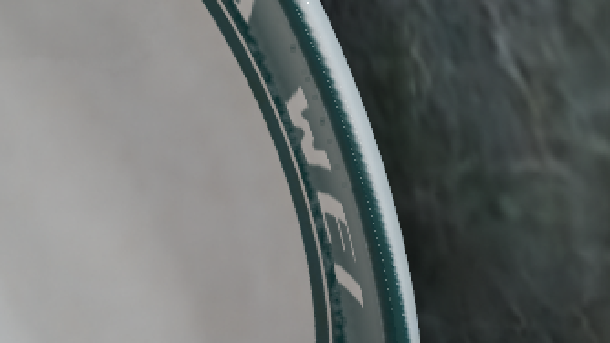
Is the point at [473, 24] further back in the scene than the point at [84, 31]? Format: JSON Answer: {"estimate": false}
How do the point at [99, 75] and the point at [494, 197] compare, which is closer to the camera? Format: JSON Answer: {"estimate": "point at [494, 197]"}
distance from camera to the point at [607, 163], in centimetres? Format: JSON Answer: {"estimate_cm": 10.0}
